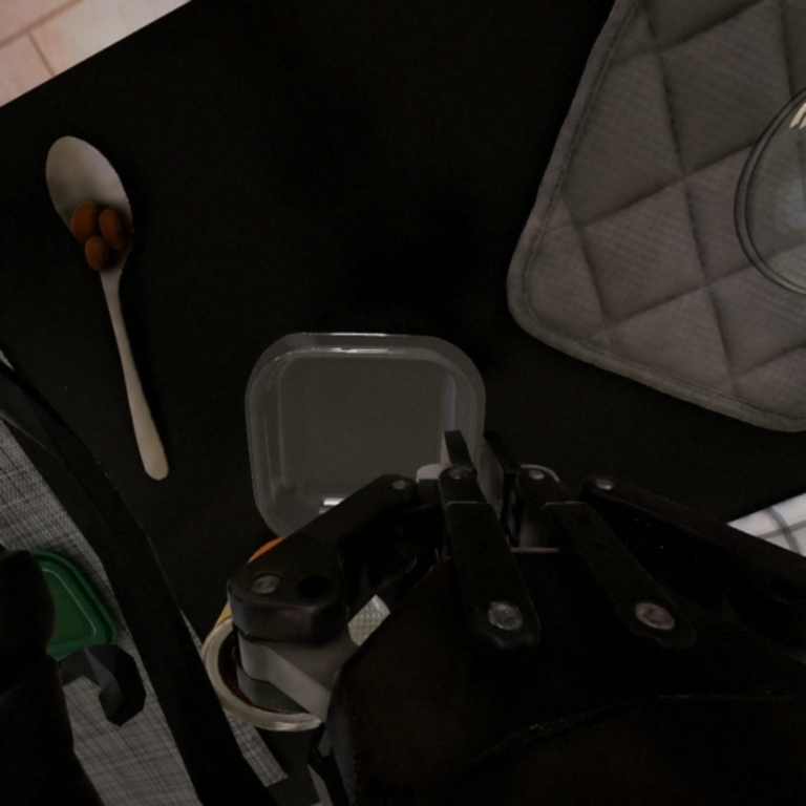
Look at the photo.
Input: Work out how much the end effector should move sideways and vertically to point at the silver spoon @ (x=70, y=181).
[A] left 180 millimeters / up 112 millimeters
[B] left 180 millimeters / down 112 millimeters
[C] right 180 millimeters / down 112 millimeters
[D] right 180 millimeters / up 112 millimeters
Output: [A] left 180 millimeters / up 112 millimeters
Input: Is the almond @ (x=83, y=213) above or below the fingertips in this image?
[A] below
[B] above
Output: [B] above
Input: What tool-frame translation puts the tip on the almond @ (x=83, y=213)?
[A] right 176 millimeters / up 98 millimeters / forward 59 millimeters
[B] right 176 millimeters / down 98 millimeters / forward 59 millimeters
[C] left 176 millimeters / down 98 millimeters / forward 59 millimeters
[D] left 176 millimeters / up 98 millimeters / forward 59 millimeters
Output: [D] left 176 millimeters / up 98 millimeters / forward 59 millimeters
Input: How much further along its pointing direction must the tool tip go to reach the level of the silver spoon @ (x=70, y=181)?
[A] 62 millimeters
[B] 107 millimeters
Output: [A] 62 millimeters
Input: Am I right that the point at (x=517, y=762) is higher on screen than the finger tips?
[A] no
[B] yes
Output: [A] no
